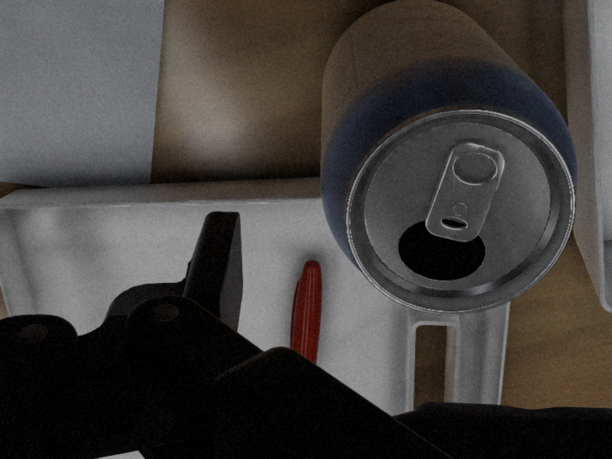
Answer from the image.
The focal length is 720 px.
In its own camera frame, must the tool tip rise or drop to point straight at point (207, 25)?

Up.

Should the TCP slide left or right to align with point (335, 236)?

Left.

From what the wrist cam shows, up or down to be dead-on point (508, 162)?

Up.

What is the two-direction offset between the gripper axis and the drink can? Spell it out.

Left by seven millimetres / up by seven millimetres.

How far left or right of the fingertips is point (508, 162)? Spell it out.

Right by sixteen millimetres.

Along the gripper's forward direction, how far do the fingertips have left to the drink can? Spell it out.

Seven millimetres.

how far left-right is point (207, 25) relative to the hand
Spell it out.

Left by seventy millimetres.

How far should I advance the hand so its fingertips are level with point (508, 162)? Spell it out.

Seven millimetres.

